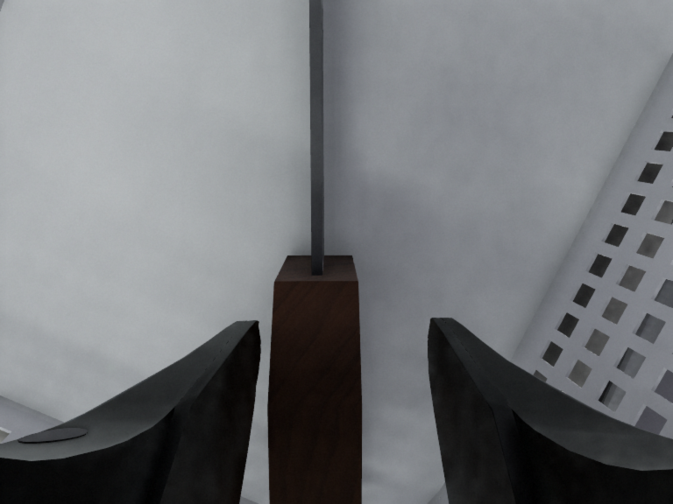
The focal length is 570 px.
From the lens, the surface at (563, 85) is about 7.2 inches away.
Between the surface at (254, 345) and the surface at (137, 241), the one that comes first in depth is the surface at (254, 345).
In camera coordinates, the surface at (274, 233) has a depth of 7.5 inches.
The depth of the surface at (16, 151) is 7.3 inches.
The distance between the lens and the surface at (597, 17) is 7.1 inches.
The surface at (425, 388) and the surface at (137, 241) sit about 4.4 inches from each other.
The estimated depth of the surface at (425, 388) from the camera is 7.8 inches.
